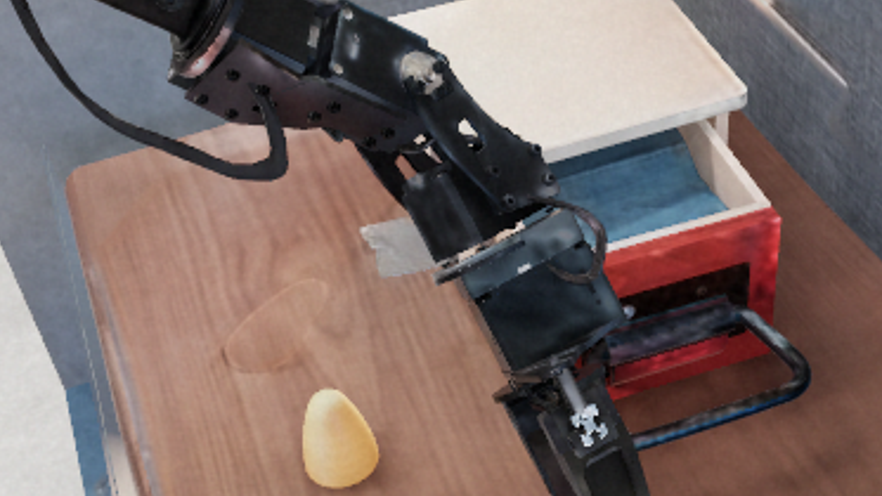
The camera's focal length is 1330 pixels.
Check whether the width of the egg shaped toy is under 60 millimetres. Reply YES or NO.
YES.
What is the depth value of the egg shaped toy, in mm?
591 millimetres.
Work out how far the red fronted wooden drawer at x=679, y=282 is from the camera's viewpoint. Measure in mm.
591 millimetres.
